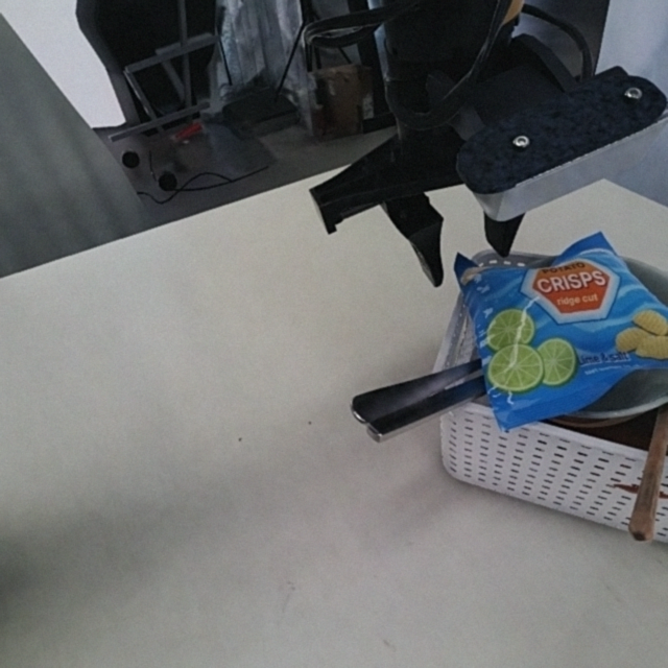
(1) Which one is closer to the lens, the brown wooden utensil at (644, 502) or the white basket at (534, 468), in this image? Tell me briefly.
Solution: Looks like the brown wooden utensil.
(2) Which is farther out, the spot at pixel (14, 195) or the spot at pixel (580, 564)? Answer in a sentence.
Solution: The spot at pixel (14, 195) is further away.
(3) From where this photo was taken, how far away is the spot at pixel (257, 323)? Tell me briefly.
Solution: Maybe 18 inches.
(4) Figure out the depth difference between the spot at pixel (557, 594) and the closer spot at pixel (507, 124)
Tell me briefly.
Solution: 3 inches farther.
